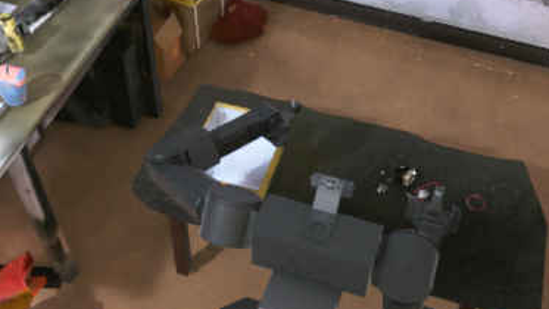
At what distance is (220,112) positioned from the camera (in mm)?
2361

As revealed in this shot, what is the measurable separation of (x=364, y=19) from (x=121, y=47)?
1321 mm

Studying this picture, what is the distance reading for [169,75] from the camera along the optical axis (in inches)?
127.15

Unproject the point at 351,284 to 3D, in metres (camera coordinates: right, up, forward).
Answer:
(0.162, -0.273, 1.500)

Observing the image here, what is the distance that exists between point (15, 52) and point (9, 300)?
0.721 metres

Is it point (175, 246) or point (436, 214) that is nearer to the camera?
point (436, 214)

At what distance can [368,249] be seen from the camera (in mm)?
1461

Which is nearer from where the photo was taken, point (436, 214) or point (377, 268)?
point (377, 268)

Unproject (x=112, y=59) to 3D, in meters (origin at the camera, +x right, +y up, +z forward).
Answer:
(-0.615, 0.363, 2.726)

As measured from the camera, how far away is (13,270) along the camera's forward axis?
217.2cm

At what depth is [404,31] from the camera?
347.2 centimetres

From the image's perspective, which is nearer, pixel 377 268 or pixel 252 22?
pixel 377 268

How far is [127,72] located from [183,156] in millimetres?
1037

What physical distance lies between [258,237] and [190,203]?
0.755 ft

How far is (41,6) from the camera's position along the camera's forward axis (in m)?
2.275

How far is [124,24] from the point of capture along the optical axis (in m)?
2.826

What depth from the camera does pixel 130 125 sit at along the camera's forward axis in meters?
3.000

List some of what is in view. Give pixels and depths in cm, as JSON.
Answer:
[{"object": "blue pink cup", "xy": [15, 81], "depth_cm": 193.2}]
